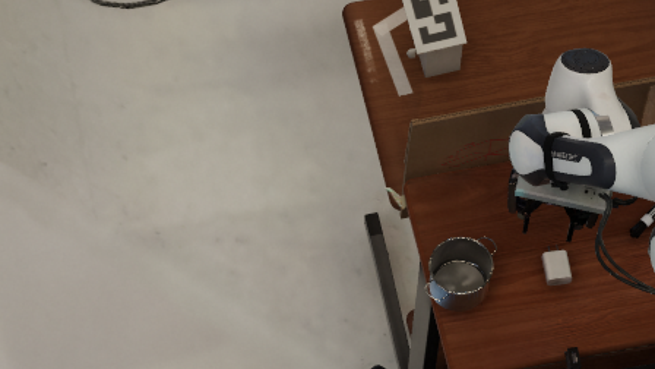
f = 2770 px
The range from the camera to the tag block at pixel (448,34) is 445 centimeters.
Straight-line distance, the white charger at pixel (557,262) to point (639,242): 14 centimeters.
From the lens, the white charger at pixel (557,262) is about 422 centimeters away.
